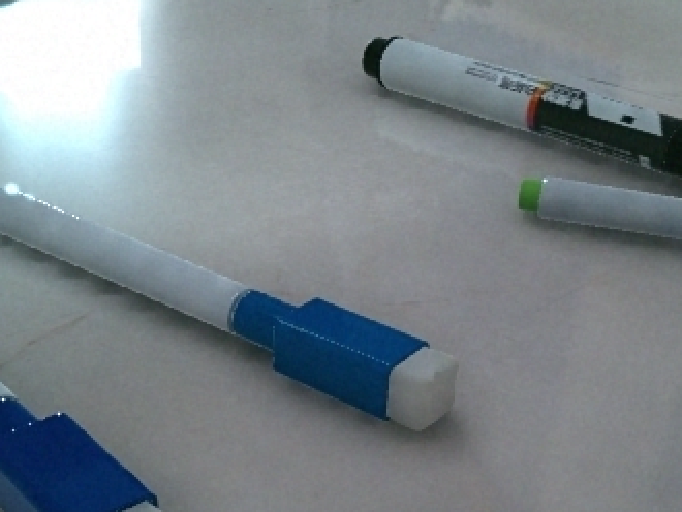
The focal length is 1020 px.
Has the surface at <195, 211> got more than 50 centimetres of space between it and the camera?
nope
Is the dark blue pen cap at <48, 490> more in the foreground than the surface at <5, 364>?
yep
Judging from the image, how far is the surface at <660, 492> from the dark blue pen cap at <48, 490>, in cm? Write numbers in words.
nine centimetres
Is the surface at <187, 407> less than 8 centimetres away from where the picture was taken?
nope
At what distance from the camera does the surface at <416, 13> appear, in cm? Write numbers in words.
forty-four centimetres
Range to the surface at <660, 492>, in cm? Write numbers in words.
fifteen centimetres
